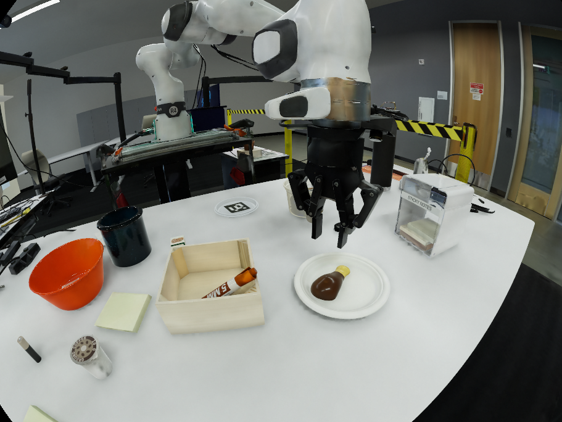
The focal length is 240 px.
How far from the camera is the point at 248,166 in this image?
1015mm

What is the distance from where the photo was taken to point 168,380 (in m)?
0.208

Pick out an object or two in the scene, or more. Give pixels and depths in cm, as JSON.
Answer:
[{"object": "white container", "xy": [419, 214], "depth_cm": 39.8}, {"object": "orange bowl", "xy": [67, 263], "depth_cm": 34.9}, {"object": "sticky notes", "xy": [118, 308], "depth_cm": 29.0}, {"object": "white plate", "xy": [356, 287], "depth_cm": 34.9}, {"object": "dark container", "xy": [123, 240], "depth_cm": 37.9}]

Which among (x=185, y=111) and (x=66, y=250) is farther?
(x=185, y=111)

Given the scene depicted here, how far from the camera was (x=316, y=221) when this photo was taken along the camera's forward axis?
1.141 ft

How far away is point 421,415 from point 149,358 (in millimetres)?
1057

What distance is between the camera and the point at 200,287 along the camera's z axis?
0.355 meters

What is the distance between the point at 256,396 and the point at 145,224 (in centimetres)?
51.9

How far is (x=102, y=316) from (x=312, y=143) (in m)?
0.400

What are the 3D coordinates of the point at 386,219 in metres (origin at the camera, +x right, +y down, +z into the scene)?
(0.262, 0.020, 0.553)

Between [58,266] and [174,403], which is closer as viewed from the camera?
[174,403]

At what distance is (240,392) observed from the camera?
20.5 cm

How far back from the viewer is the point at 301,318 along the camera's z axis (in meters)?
0.304

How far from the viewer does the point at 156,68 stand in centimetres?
66.4

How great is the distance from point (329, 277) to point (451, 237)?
0.281m

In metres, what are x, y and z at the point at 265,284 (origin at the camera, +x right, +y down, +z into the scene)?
(-0.025, 0.117, 0.370)

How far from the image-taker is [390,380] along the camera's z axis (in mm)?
202

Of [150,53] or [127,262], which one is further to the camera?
[150,53]
